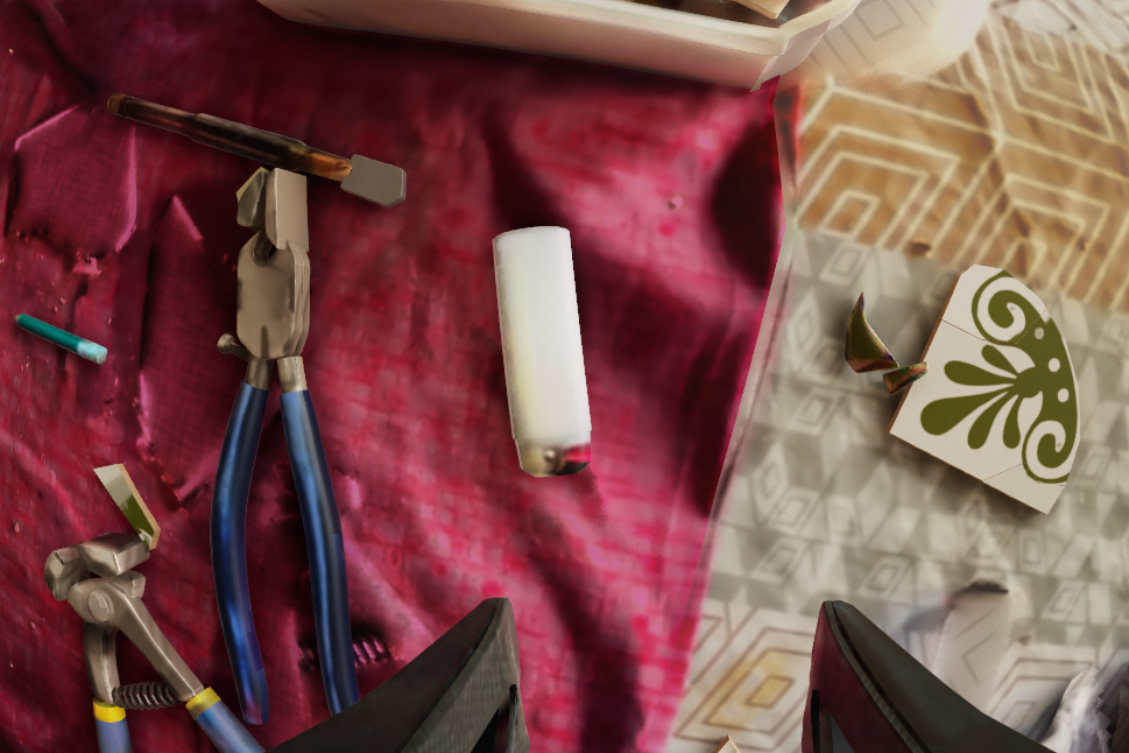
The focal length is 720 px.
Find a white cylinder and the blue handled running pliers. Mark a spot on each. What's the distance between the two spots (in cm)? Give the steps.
White cylinder: pixel (547, 347), depth ≈ 21.8 cm
Blue handled running pliers: pixel (268, 212), depth ≈ 20.9 cm
Offset across the image ≈ 10.3 cm
Depth offset = 21.8 − 20.9 = 0.9 cm
Straight-line distance = √(offset across the image² + depth offset²) = √(10.3² + 0.9²) = 10.3 cm
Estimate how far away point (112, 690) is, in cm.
20.0
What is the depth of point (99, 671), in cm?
19.9
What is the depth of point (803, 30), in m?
0.190
